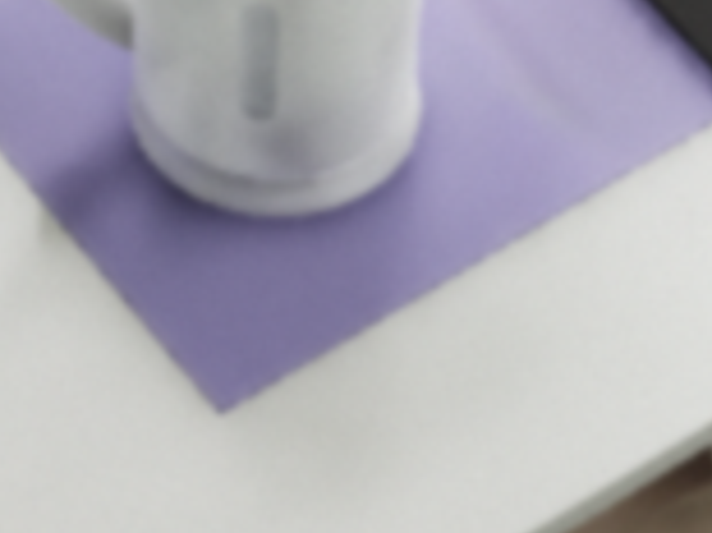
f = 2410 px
distance from camera to the surface at (84, 415) (inches) ... 41
depth to the purple mat at (507, 135) (inches) ... 45
real distance the purple mat at (507, 135) to the surface at (163, 489) (inches) ... 10
the surface at (140, 149) depth estimate (inches) ... 45
distance camera to the surface at (296, 112) (inches) ... 42
estimated depth of the surface at (163, 489) (inches) ... 40
lens-to-surface at (254, 406) distance (inches) ... 42
